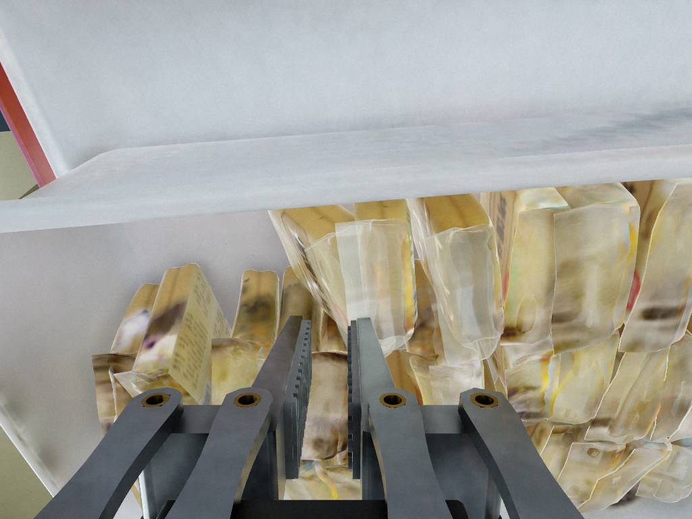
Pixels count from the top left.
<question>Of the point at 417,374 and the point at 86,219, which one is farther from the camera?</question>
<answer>The point at 417,374</answer>
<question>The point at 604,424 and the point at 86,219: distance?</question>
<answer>208 mm</answer>
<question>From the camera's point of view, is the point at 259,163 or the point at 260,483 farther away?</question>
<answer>The point at 259,163</answer>
